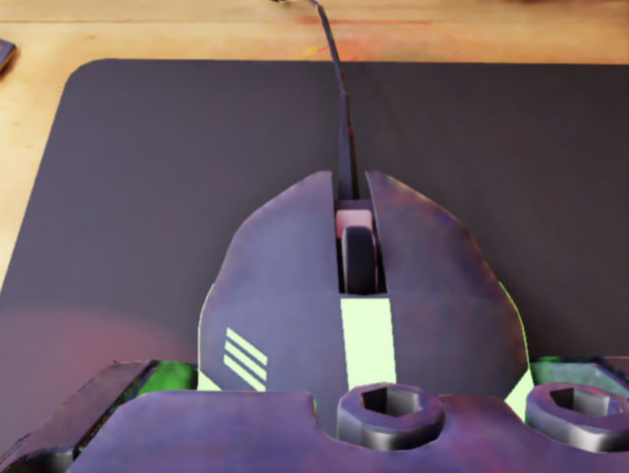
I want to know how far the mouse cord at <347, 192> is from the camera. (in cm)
12.8 centimetres.
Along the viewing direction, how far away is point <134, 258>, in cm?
14.9 centimetres.
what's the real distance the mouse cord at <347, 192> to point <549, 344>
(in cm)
6.8 centimetres.
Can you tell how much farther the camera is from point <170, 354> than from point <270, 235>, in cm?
2.6 centimetres.
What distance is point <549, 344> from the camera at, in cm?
13.7 centimetres.
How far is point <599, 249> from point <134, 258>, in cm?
13.6 centimetres.
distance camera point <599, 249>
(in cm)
14.9 centimetres.
